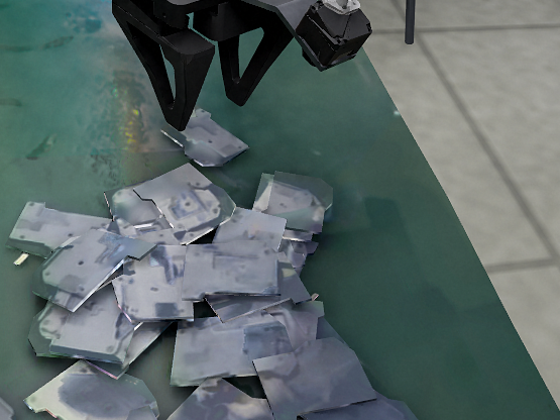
Find the depth of the spot at pixel [437, 21]. Give it in cm. -> 219.8 cm
Is the camera more than 40 cm away from the spot at pixel [73, 107]? True or false? -> True
In this picture, how far from the camera is the spot at pixel [130, 269] in cm? -> 44.8 cm
what is distance of the grey plate seen at [207, 139] to the camera
Give it in cm. -> 55.0 cm
